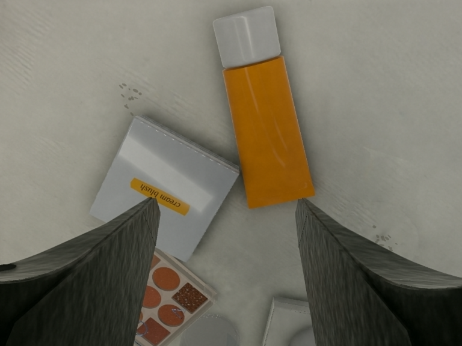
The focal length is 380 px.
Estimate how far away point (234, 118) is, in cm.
22.1
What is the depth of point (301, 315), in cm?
26.3
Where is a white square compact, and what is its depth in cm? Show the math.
Pixel: (185, 217)
Edges: (112, 162), (215, 214)
Size in the image = √((215 - 112)² + (214 - 162)²) = 115 px
Real size ≈ 7.1 cm
Depth = focal length · real size / size in the image = 380 · 7.1 / 115 = 23.5 cm
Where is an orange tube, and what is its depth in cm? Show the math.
Pixel: (263, 109)
Edges: (235, 139), (298, 125)
Size in the image = √((298 - 235)² + (139 - 125)²) = 65 px
Real size ≈ 3.8 cm
Depth = focal length · real size / size in the image = 380 · 3.8 / 65 = 22.2 cm
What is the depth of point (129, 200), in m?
0.240
